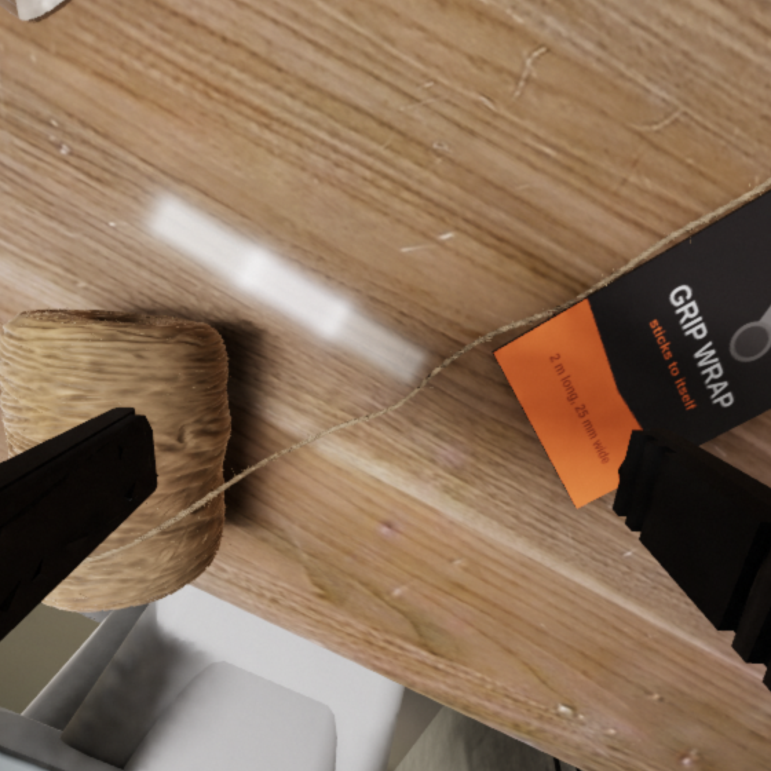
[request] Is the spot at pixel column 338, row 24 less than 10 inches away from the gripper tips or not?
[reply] yes
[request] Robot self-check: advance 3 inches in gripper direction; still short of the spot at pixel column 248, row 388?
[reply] yes
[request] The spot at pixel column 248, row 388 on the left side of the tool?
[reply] yes
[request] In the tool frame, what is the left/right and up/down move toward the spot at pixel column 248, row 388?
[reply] 2.8 inches to the left / 1.0 inches down
